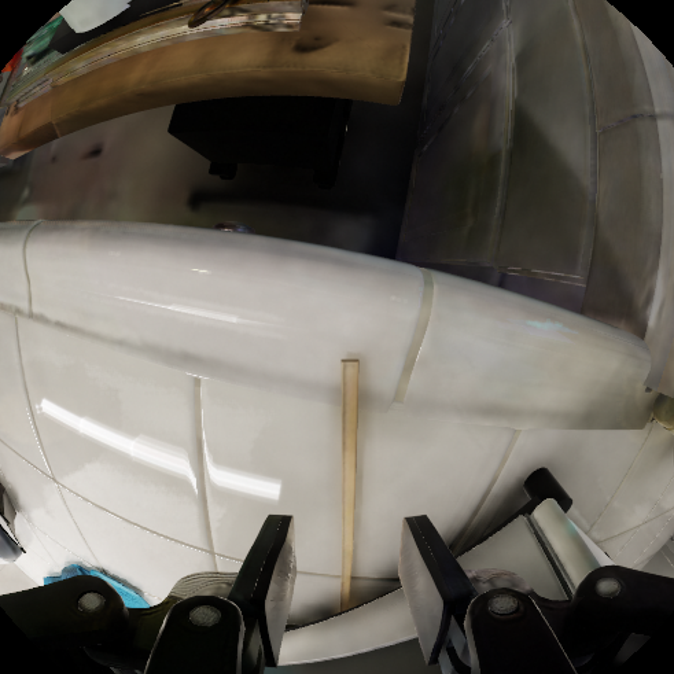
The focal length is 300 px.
Taking depth into account, what's the distance between the thin wooden stick located at (x=352, y=424) and the surface at (x=81, y=347) (inches)?
4.1 inches
What's the depth to the thin wooden stick located at (x=352, y=424) (inches)?
3.3 inches
depth of the surface at (x=81, y=347)
(Unit: inches)
3.3 inches
So how far away from us is the surface at (x=346, y=494) in this picture (inches)?
3.6 inches
